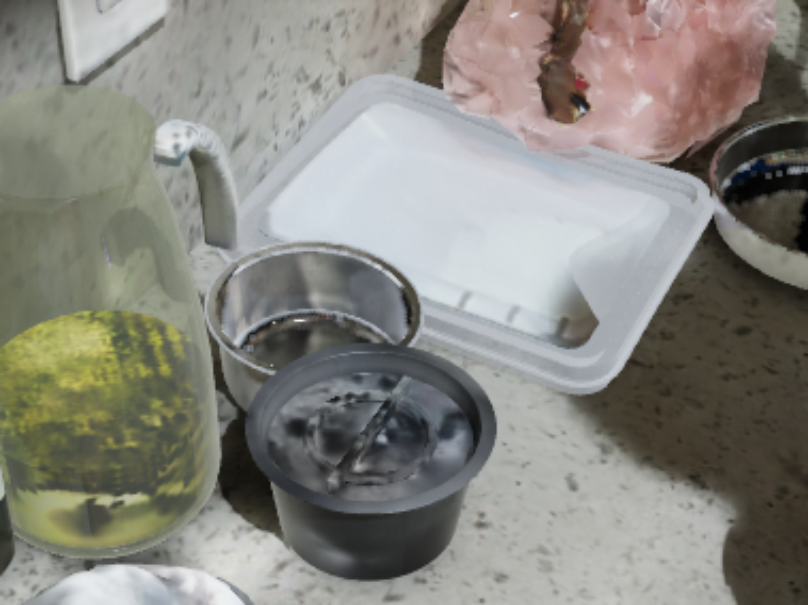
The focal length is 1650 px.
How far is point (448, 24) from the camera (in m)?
1.010
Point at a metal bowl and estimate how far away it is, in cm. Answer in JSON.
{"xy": [802, 218], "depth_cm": 85.4}
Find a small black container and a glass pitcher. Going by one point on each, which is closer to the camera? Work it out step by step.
Small black container: at (331, 454), depth: about 66.4 cm
Glass pitcher: at (99, 229), depth: about 59.2 cm
Comparison: 59.2 < 66.4
Closer: glass pitcher
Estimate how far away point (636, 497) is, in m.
0.709
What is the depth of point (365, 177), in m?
0.867
